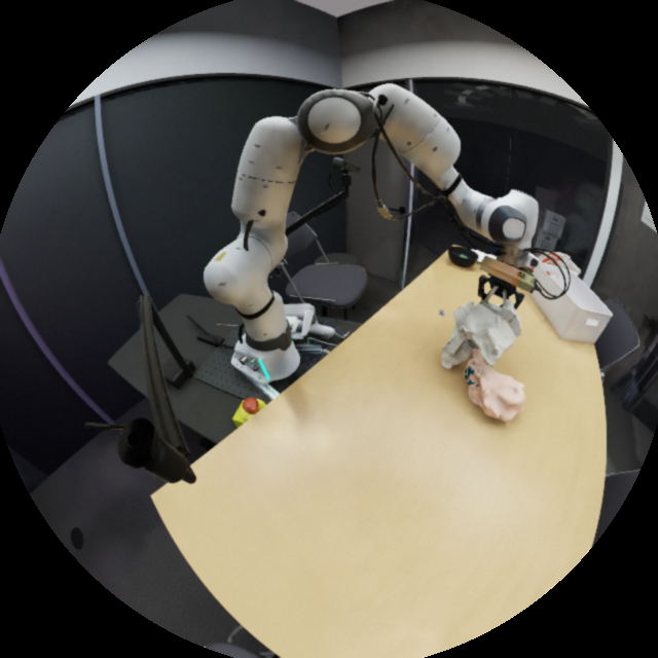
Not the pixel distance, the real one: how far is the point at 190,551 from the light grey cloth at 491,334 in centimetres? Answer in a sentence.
A straight line from the point at 190,551 to the light grey cloth at 491,334 would be 78.2 centimeters long.

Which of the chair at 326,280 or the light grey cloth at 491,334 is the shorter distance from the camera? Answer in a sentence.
Measured from the camera, the closer of the chair at 326,280 and the light grey cloth at 491,334 is the light grey cloth.

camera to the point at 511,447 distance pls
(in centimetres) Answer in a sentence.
The camera is separated from the point at 511,447 by 37.5 centimeters.

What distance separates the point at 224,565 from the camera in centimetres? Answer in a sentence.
The point at 224,565 is at a depth of 24.2 centimeters.

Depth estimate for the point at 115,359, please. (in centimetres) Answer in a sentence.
From the viewpoint of this photo, the point at 115,359 is 81.5 centimeters away.

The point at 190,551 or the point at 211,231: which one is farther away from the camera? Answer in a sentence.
Of the point at 190,551 and the point at 211,231, the camera is farther from the point at 211,231.

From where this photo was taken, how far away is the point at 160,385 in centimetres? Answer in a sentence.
The estimated depth of the point at 160,385 from the camera is 26.7 centimeters.

